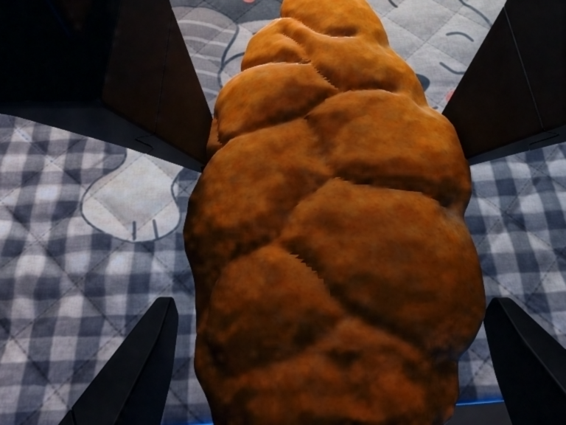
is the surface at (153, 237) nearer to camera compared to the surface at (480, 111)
no
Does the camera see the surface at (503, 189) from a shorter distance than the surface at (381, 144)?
no
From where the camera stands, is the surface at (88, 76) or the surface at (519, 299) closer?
surface at (88, 76)
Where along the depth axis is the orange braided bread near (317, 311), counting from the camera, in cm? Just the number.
9.5
